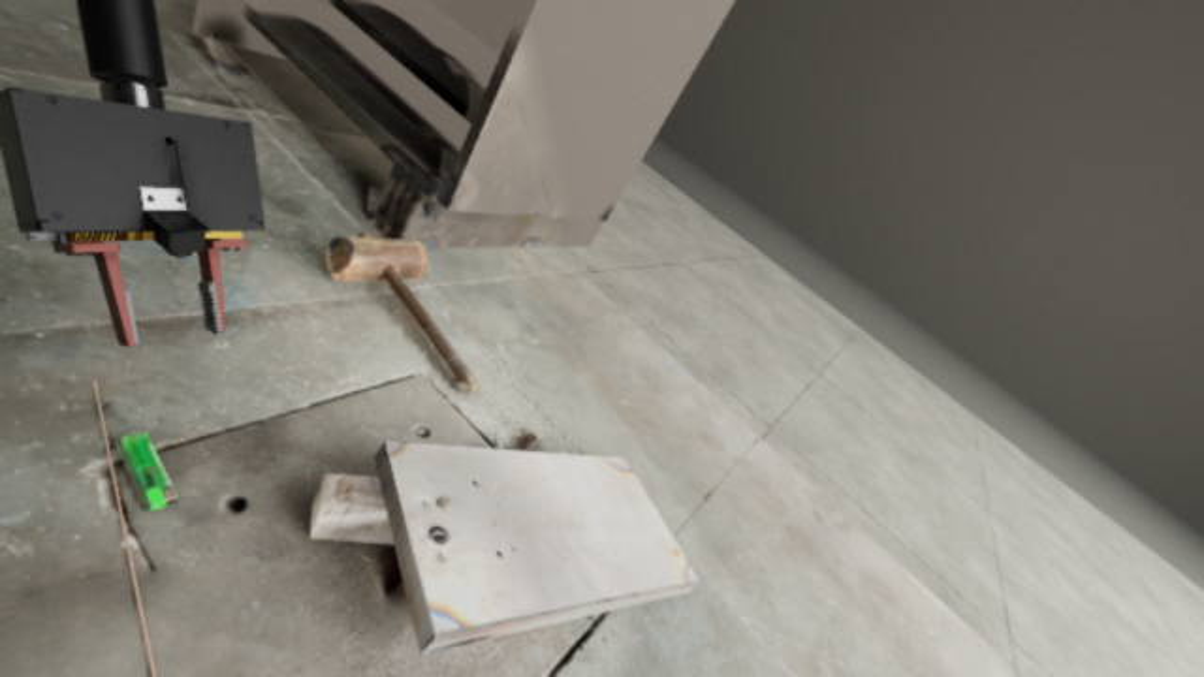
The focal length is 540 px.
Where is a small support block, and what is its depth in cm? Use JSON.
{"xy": [369, 523], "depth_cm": 52.3}
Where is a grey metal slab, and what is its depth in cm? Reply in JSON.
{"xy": [497, 514], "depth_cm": 56.7}
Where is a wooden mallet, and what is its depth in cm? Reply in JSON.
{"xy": [409, 264], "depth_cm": 88.6}
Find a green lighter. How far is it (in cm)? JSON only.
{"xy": [151, 467], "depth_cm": 48.2}
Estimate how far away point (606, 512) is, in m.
0.687
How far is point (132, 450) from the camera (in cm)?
48.4
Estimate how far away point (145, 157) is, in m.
0.389
